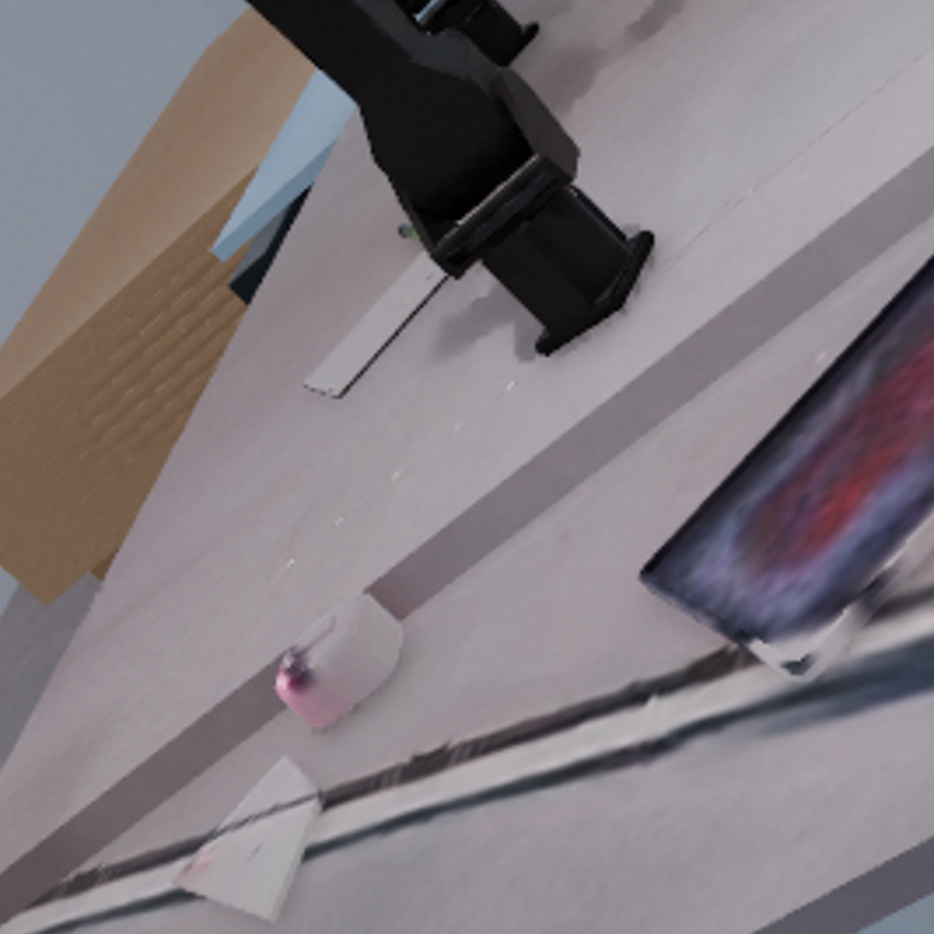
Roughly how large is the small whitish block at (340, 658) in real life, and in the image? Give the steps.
Actual size ≈ 6.9 cm
Endpoints: (290, 709), (387, 612)
Size in pixels = √((387 − 290)² + (709 − 612)²) = 137 px
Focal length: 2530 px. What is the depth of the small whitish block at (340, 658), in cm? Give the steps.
Depth = focal length × actual size ÷ size in pixels = 2530 × 6.9 ÷ 137 = 127.4 cm
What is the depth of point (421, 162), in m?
1.31
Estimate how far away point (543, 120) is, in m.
1.31
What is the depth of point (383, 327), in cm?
168.3
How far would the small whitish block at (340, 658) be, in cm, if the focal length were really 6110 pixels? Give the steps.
Depth = focal length × actual size ÷ size in pixels = 6110 × 6.9 ÷ 137 = 307.7 cm
